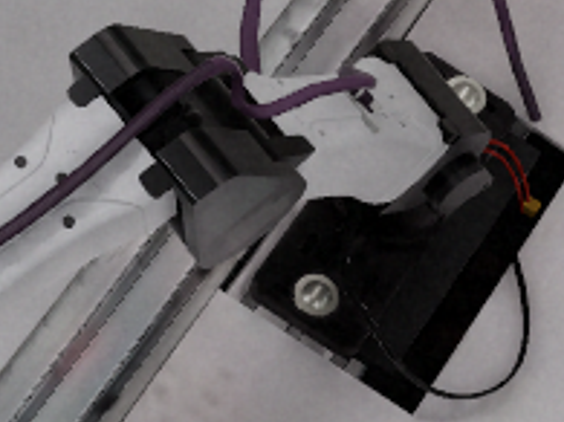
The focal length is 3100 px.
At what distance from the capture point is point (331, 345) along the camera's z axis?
172.4cm

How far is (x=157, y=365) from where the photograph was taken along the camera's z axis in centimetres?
172.1

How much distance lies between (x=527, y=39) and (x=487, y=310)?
0.187 meters

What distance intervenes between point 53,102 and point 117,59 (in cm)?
42.3

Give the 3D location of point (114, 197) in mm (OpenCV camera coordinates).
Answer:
(-72, -6, 1334)

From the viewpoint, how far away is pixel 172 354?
1709 millimetres

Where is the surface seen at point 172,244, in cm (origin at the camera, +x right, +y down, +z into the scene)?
(-6.2, 1.9, 175.9)

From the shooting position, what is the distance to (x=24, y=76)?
69.77 inches

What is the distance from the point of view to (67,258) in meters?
1.349

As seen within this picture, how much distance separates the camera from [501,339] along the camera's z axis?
1762mm

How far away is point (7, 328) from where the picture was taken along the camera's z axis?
1.696 m

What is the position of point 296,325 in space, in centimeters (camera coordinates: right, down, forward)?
(0.8, 6.4, 172.7)

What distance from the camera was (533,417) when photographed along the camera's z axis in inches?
68.64

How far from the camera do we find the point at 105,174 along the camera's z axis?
1337 mm

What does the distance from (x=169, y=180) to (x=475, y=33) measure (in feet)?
1.811
